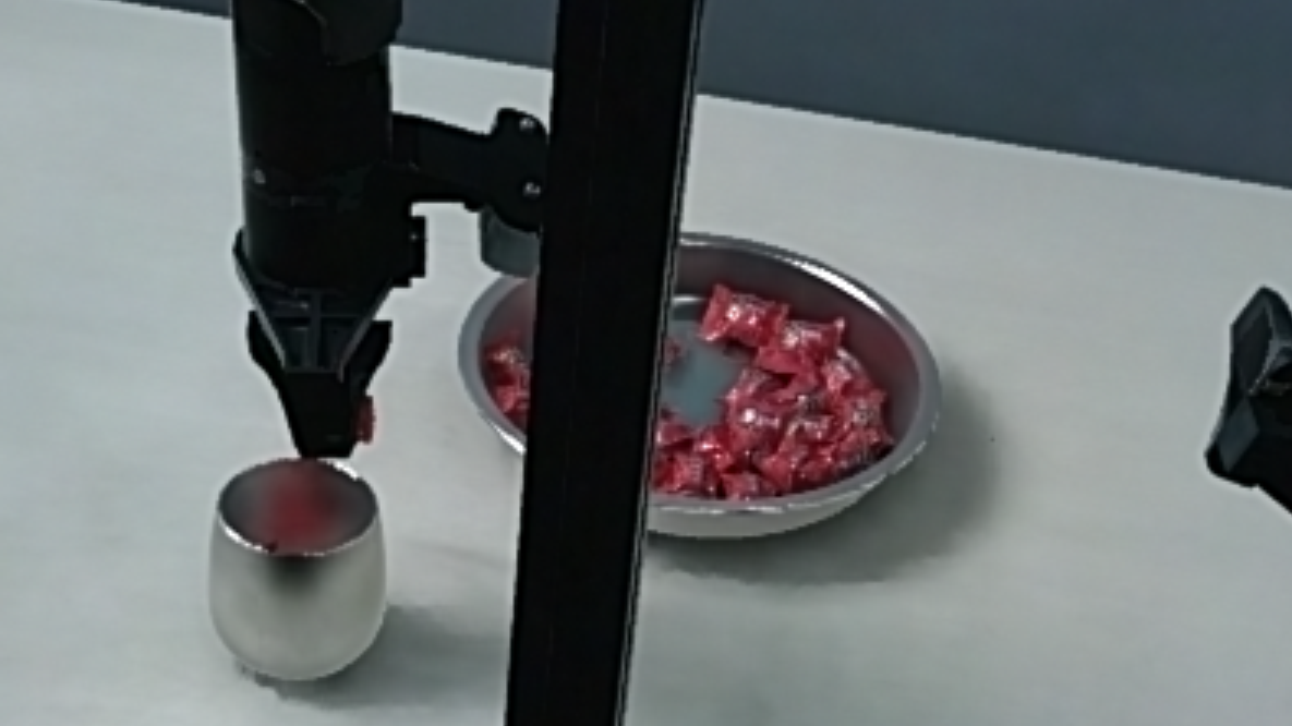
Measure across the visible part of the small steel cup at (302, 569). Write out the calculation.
True size ≈ 7.1 cm
Edge pixels: (209, 569), (385, 569)
Size in the image = 385 - 209 = 176 px
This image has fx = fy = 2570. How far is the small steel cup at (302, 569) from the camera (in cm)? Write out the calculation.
Depth = focal length × true size / size in the image = 2570 × 7.1 / 176 = 103.7 cm
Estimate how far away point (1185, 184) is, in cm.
149.8
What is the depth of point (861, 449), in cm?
121.4
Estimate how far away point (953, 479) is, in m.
1.246
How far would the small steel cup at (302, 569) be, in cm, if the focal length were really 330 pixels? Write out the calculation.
Depth = focal length × true size / size in the image = 330 × 7.1 / 176 = 13.3 cm
